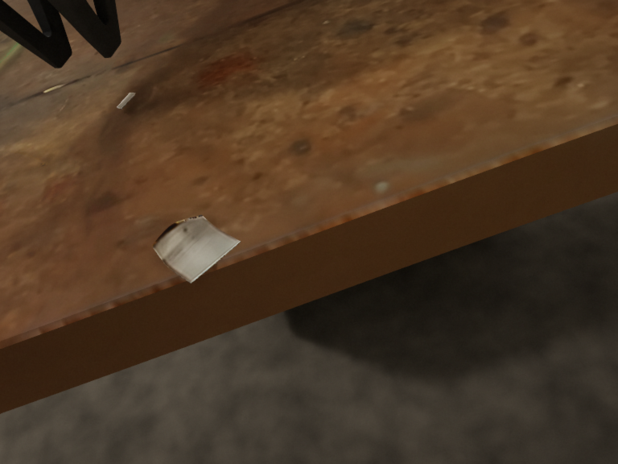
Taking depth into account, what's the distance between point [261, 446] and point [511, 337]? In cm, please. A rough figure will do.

47 cm

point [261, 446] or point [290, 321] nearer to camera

point [261, 446]

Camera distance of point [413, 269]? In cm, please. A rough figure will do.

116 cm

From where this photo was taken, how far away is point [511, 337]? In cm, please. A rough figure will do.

101 cm

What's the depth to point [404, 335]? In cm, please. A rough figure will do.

107 cm

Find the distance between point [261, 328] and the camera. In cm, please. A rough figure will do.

116 cm

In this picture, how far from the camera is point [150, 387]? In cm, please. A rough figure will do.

113 cm

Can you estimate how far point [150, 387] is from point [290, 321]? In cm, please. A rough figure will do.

30 cm

